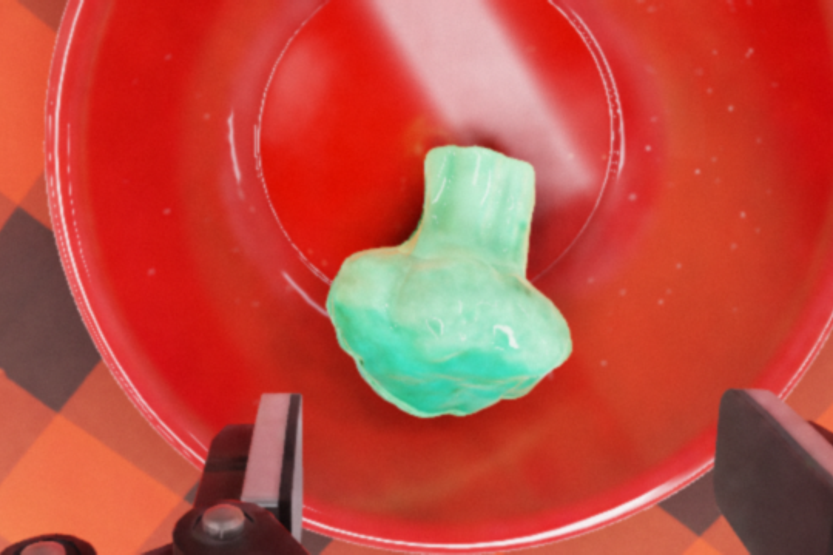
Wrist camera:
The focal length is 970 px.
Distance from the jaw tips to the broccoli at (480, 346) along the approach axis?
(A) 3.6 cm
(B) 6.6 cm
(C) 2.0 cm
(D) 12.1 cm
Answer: (A) 3.6 cm
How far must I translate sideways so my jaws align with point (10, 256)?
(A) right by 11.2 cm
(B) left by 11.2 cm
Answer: (B) left by 11.2 cm
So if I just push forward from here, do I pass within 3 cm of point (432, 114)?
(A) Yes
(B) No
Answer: (B) No
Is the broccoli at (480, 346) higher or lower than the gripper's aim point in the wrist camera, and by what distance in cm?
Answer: Up by 0.2 cm
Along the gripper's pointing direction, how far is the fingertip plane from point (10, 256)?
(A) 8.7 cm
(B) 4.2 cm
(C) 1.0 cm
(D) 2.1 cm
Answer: (A) 8.7 cm
